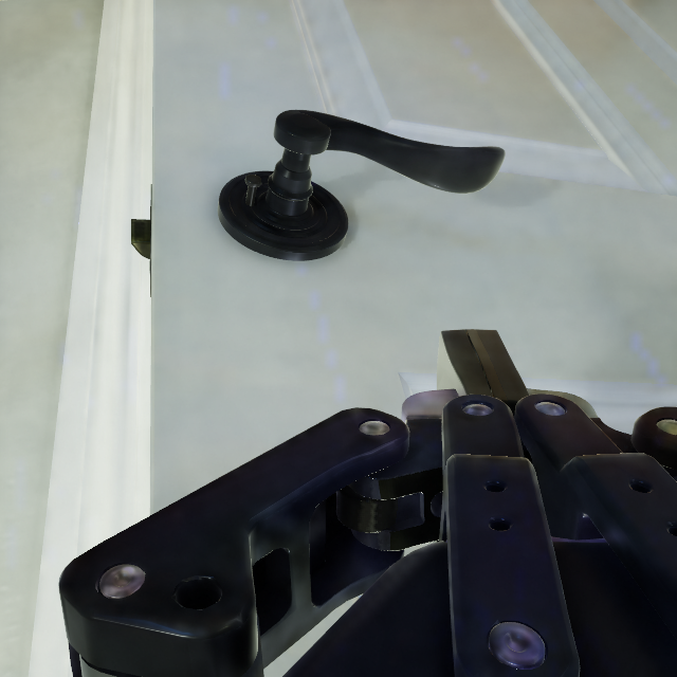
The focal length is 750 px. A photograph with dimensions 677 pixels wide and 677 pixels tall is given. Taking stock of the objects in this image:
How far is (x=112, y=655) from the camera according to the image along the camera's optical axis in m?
0.083

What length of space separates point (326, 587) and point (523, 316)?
26.6cm

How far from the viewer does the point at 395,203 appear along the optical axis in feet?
1.335

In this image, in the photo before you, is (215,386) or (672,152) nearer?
(215,386)

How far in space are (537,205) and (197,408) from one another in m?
0.263

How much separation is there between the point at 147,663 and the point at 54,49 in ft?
3.129

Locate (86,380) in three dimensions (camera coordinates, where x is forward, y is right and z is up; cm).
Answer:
(51.9, -17.6, -2.9)

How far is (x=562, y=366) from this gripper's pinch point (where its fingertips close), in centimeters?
18.7

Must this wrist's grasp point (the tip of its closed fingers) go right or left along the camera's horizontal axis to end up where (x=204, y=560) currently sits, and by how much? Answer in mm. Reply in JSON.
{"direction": "left", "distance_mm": 45}

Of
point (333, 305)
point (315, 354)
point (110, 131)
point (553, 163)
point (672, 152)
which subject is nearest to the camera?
point (315, 354)

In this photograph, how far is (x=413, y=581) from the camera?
9.0 centimetres

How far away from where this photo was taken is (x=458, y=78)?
55.0cm

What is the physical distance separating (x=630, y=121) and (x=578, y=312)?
10.70 inches

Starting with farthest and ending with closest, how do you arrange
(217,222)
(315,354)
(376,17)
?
(376,17) > (217,222) > (315,354)

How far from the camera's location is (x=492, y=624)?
74mm

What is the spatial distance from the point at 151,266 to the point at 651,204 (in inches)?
12.97

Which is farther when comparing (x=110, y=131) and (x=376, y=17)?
(x=110, y=131)

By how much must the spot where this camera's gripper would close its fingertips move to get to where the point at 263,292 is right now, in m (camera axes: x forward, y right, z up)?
(0.157, -0.062, 0.028)

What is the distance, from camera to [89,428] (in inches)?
19.33

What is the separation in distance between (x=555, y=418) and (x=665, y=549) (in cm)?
3.9

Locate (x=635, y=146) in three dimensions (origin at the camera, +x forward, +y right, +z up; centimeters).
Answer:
(55.5, 22.1, 14.3)

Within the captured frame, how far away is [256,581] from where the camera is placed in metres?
0.111

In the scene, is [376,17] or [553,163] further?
[376,17]

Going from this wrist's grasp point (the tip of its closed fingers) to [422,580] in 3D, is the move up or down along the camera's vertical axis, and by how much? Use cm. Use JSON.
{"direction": "down", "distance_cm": 2.1}

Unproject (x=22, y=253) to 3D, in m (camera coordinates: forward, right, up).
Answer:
(0.636, -0.269, 0.073)

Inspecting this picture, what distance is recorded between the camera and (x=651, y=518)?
0.296ft

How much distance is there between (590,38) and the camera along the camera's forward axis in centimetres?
69.4
